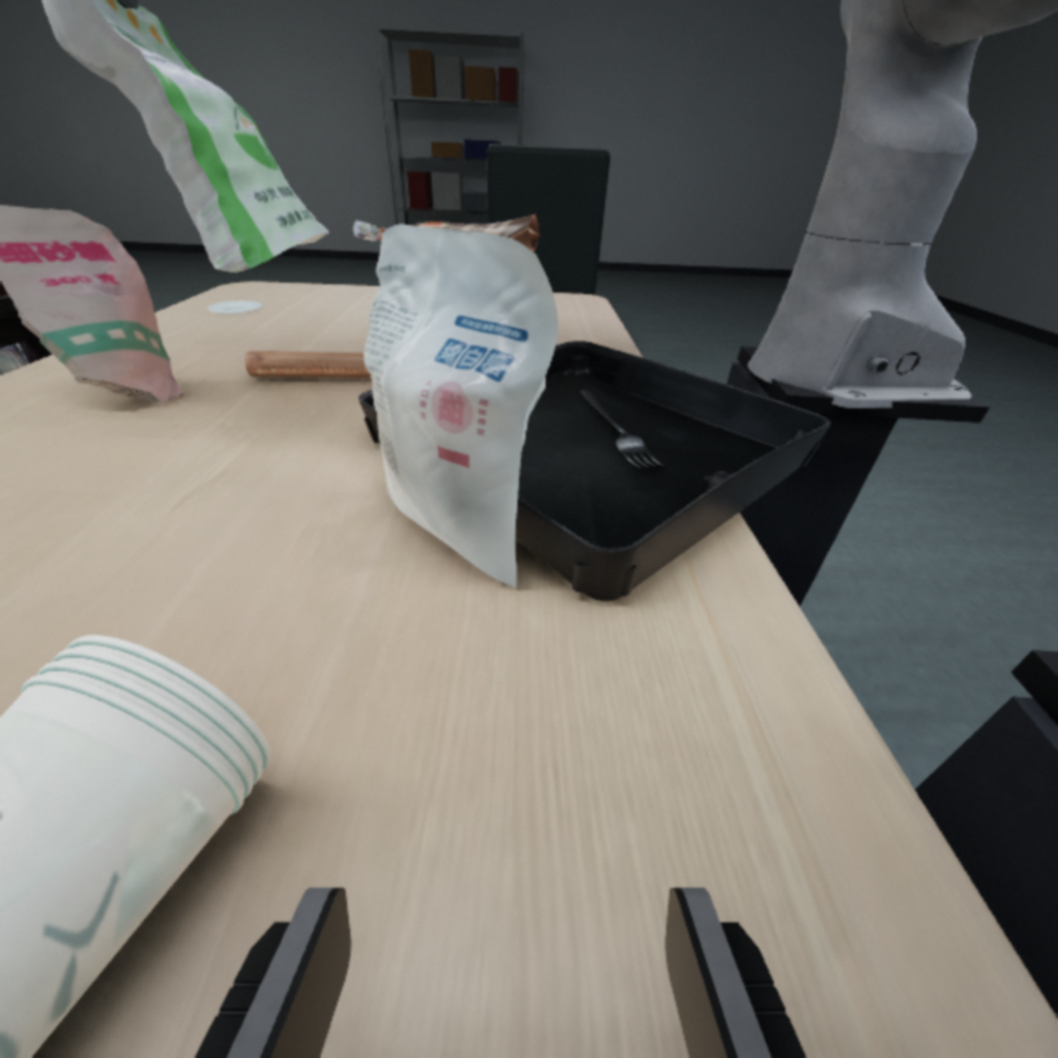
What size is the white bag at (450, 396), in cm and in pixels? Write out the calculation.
Physical size ≈ 15.9 cm
Endpoints: (428, 531), (479, 231)
Apparent size = √((479 − 428)² + (531 − 231)²) = 304 px
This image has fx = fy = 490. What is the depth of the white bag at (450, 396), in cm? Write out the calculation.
Distance = focal length × physical size / apparent size = 490 × 15.9 / 304 = 25.6 cm
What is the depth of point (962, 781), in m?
0.261
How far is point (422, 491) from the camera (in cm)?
27.8
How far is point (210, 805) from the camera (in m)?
0.148
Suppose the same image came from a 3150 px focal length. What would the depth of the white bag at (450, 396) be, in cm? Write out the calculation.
Distance = focal length × physical size / apparent size = 3150 × 15.9 / 304 = 164.8 cm
